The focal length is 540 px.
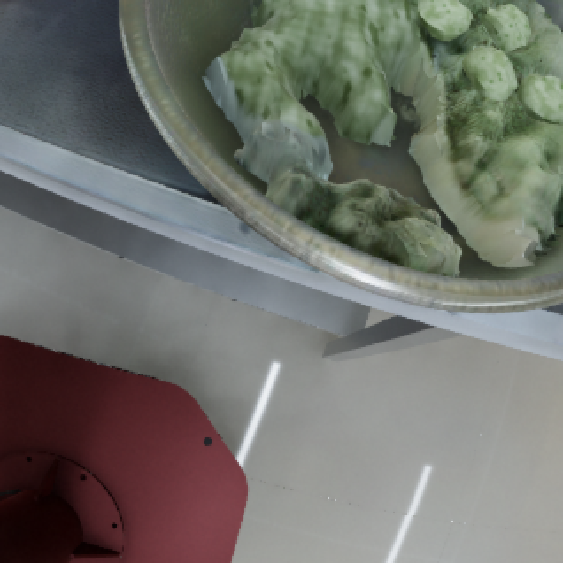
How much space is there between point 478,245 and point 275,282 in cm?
68.4

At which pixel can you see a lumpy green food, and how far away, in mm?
(514, 181), 190 mm

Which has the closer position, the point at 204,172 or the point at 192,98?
the point at 204,172

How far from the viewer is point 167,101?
132mm

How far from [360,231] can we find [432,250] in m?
0.024

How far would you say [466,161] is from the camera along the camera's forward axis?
7.97 inches

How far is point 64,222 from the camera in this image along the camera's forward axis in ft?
2.833

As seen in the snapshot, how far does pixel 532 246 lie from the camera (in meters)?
0.178

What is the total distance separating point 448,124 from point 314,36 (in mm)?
68

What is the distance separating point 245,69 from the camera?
0.195 meters

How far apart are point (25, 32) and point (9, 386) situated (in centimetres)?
67.5

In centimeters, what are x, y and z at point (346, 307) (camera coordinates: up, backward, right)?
(-4.4, -88.7, 10.6)

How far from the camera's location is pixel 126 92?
22.1cm

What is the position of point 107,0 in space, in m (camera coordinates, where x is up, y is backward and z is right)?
(0.140, -0.235, -0.088)

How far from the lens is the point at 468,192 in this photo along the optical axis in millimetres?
204

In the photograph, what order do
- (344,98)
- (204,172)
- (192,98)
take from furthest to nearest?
(344,98) > (192,98) > (204,172)

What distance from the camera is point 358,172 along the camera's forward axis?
0.726ft
